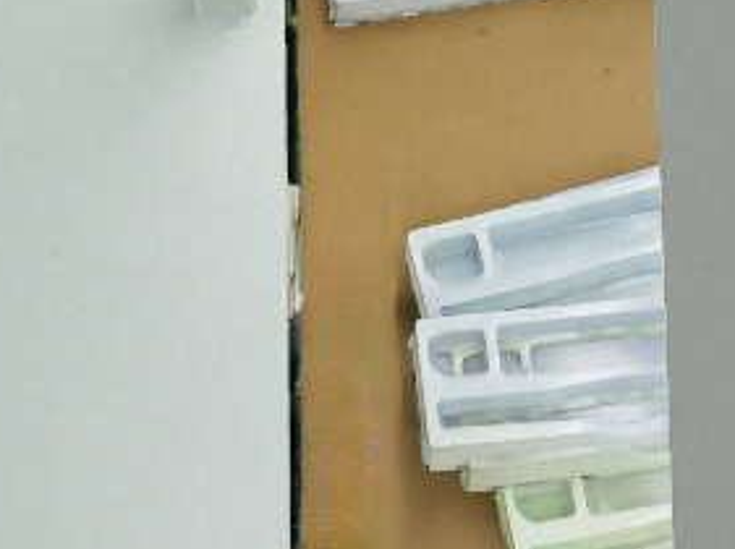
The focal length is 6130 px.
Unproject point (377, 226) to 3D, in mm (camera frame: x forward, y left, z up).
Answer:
(4572, -8, 36)

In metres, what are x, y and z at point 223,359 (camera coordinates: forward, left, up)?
(3.951, 0.093, -0.055)

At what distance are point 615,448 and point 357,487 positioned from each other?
0.661ft

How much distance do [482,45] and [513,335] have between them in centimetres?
27.4

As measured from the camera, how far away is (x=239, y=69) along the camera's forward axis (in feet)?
13.21

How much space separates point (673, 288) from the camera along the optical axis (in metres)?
3.42

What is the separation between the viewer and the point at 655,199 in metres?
4.52

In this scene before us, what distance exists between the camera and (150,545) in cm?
390.5

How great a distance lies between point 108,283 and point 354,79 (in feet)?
2.23

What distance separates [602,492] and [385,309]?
0.712 feet

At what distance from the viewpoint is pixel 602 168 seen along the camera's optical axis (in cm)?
458.2

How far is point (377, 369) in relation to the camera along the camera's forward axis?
14.859ft

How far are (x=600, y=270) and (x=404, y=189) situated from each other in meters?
0.18

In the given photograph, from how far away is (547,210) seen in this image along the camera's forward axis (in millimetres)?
4498

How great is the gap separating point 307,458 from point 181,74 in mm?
552

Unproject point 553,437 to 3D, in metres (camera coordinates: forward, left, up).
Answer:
(4.408, -0.133, -0.117)

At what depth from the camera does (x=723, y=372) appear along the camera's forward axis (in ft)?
11.16

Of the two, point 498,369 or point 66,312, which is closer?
point 66,312

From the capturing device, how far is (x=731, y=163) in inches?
135.80
